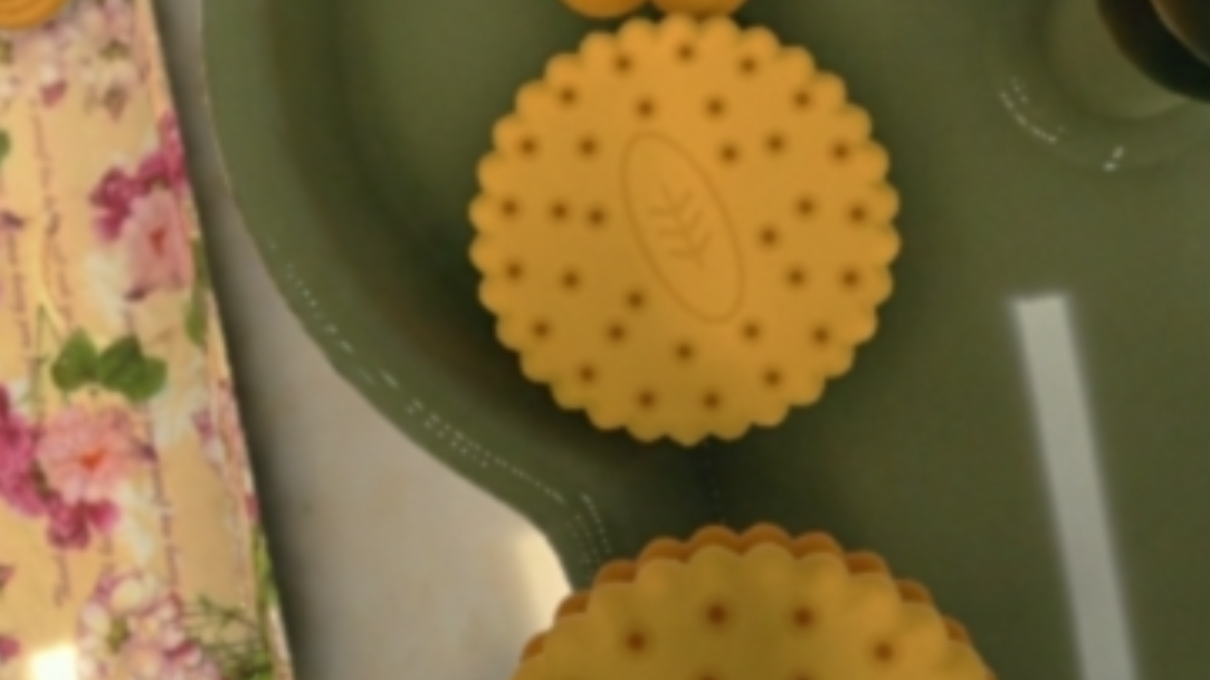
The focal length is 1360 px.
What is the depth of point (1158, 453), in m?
0.156
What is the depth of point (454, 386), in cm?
14.9
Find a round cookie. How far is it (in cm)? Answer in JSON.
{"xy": [648, 206], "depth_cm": 14.8}
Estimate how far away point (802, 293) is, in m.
0.147
